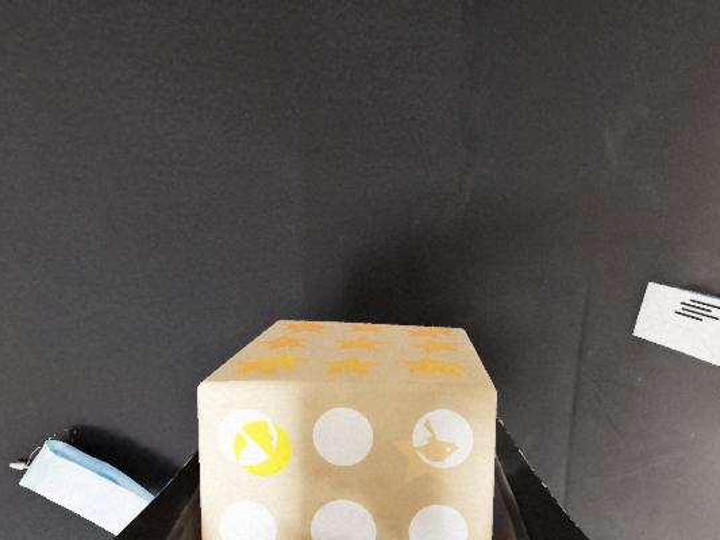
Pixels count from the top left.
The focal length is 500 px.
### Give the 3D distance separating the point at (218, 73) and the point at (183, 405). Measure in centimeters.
Around 16.1 centimeters, point to point.

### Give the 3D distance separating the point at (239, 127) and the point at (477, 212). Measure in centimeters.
Around 14.1 centimeters, point to point.

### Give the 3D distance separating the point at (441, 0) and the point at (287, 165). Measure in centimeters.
Around 11.9 centimeters, point to point.

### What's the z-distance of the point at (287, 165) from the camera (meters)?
0.247 meters from the camera.

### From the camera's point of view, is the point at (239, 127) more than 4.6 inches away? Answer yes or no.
Yes

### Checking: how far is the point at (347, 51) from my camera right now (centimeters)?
That's 24.6 centimeters.

